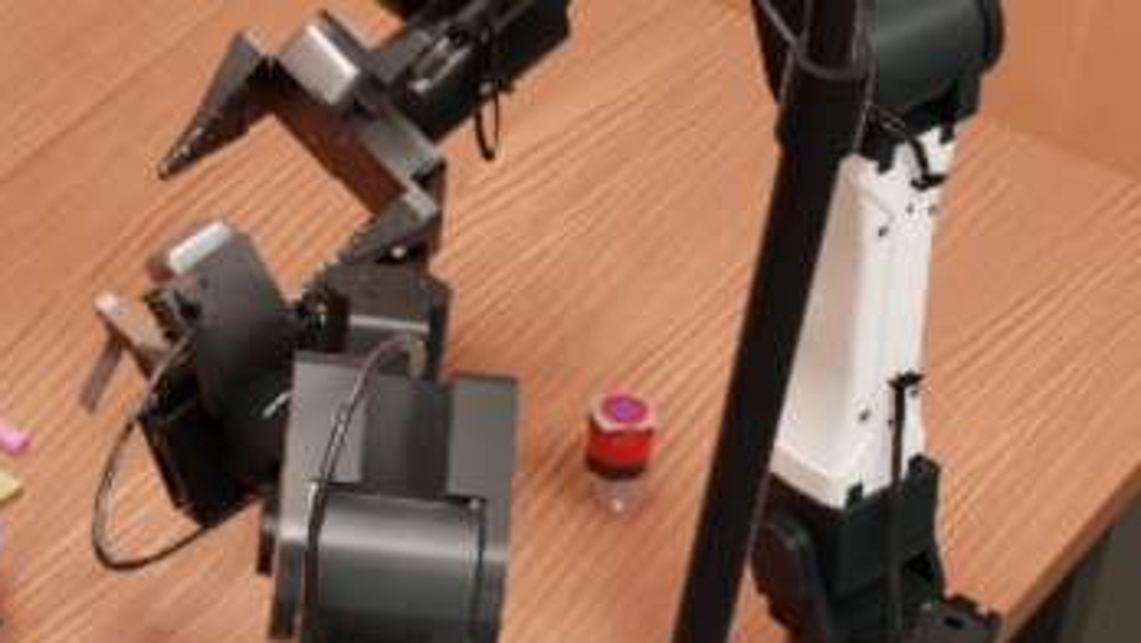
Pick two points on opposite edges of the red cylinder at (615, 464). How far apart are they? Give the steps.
Physical size ≈ 6.1 cm
Edges: (609, 508), (625, 393)
Apparent size = √((625 - 609)² + (508 - 393)²) = 116 px
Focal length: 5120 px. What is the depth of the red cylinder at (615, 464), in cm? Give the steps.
Depth = focal length · physical size / apparent size = 5120 · 6.1 / 116 = 269.2 cm
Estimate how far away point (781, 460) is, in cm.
244.1
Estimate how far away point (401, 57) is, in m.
2.43
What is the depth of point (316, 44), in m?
2.43
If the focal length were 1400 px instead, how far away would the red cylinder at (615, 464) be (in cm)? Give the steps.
Depth = focal length · physical size / apparent size = 1400 · 6.1 / 116 = 73.6 cm
